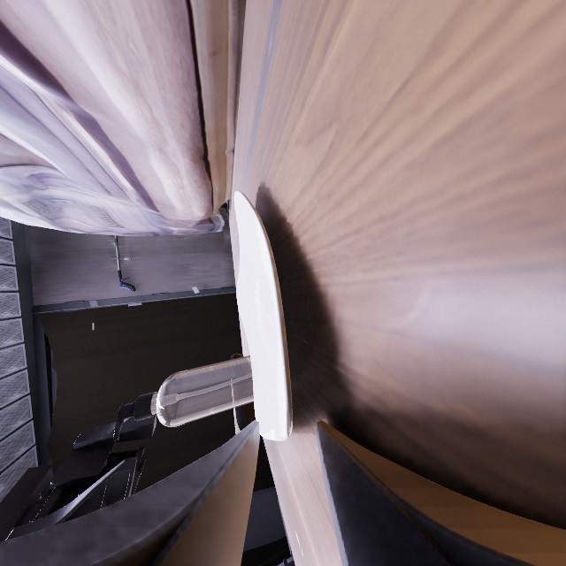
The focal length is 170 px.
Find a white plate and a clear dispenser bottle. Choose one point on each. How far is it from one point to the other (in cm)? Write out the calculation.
White plate: pixel (257, 334), depth ≈ 23.9 cm
Clear dispenser bottle: pixel (182, 400), depth ≈ 23.2 cm
Offset in the image plane ≈ 13.2 cm
Depth offset = 23.9 - 23.2 = 0.7 cm
Total distance = √(offset in the image plane² + depth offset²) = √(13.2² + 0.7²) = 13.2 cm
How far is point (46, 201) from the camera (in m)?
0.530
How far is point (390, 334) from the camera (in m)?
0.049
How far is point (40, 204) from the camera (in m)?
0.538
